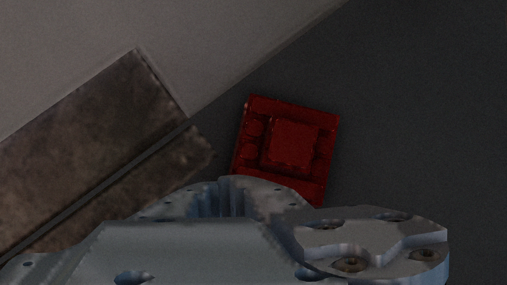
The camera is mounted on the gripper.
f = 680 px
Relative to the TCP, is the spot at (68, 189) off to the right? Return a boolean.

false

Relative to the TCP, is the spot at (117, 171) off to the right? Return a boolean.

false

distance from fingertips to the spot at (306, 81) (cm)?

8.8 centimeters

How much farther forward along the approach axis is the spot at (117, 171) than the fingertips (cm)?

6.0 centimeters

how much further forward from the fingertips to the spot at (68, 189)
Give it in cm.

5.8 centimeters

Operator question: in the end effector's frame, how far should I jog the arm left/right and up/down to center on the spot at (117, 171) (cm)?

5.7 centimeters left and 1.4 centimeters down

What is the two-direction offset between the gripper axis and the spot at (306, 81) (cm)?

0.9 centimeters right and 1.3 centimeters up

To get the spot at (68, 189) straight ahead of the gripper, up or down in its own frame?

down

